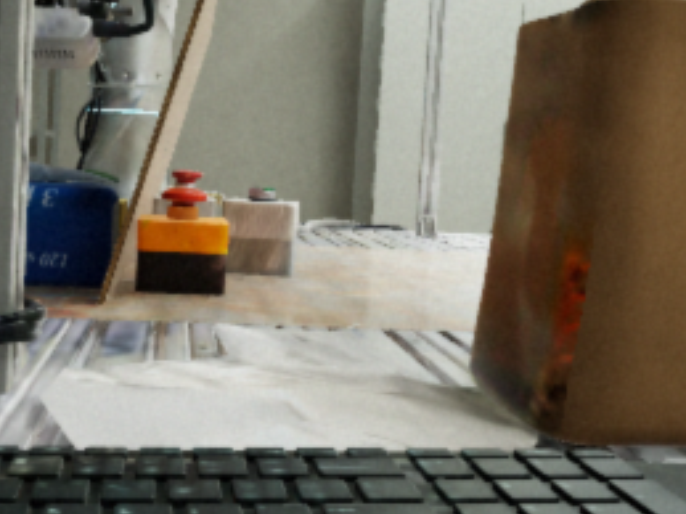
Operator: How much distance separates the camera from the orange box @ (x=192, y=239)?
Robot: 27.9 inches.
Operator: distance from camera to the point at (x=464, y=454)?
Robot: 12.1 inches.
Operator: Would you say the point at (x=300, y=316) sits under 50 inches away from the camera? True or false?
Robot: True.
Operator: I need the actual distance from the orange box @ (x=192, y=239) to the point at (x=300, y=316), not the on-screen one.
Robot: 4.8 inches.
